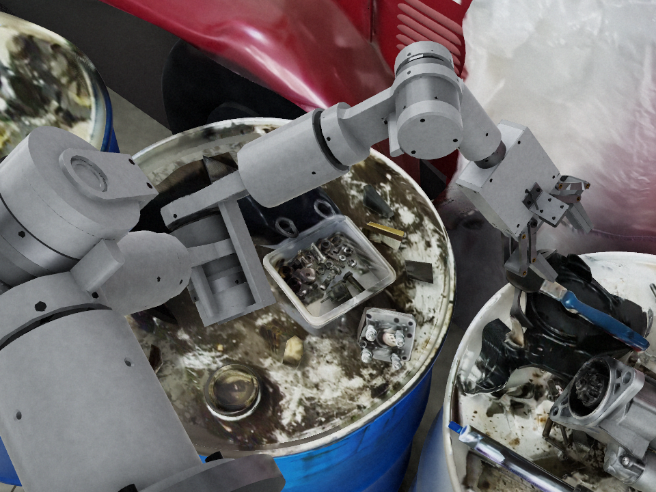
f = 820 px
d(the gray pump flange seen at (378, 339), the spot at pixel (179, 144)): 49.7 cm
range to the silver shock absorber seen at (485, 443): 104.2 cm
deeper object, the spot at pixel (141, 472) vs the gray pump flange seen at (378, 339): the gray pump flange seen at (378, 339)
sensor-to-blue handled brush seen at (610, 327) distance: 107.6 cm
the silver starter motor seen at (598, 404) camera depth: 98.5 cm
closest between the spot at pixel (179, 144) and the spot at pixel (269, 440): the spot at pixel (269, 440)
